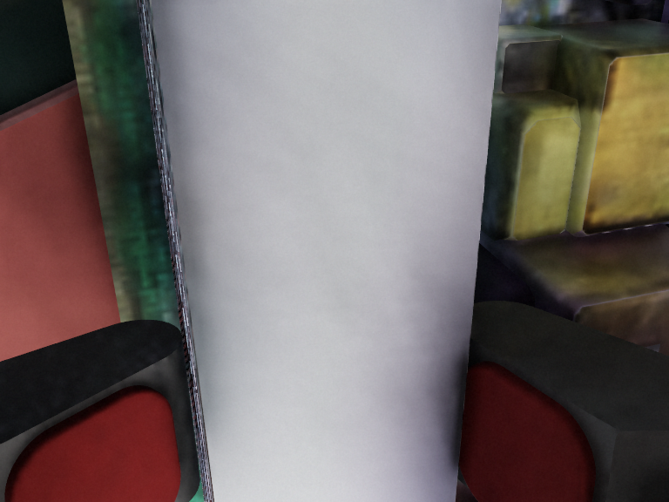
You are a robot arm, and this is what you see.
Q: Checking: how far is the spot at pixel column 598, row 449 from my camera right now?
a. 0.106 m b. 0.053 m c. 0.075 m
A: a.
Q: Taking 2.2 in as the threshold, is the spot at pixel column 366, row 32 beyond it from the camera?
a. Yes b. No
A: a.
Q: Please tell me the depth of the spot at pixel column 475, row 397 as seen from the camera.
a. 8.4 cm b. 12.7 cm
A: b.
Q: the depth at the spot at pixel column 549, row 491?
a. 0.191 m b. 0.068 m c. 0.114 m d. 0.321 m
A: c.
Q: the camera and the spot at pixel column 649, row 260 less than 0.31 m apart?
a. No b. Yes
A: b.
